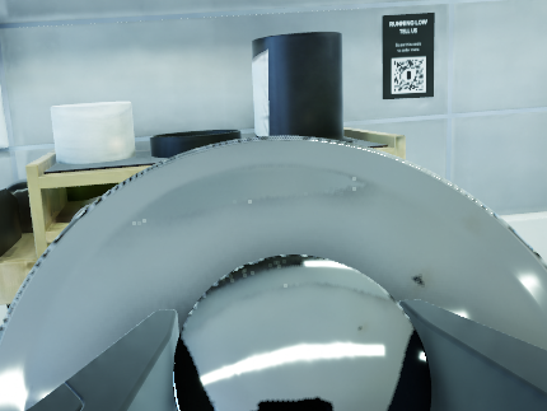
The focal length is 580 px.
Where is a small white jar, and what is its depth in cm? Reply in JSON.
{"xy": [107, 131], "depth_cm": 42.4}
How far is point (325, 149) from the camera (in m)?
0.14
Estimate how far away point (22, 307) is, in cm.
12.7
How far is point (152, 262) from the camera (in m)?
0.13
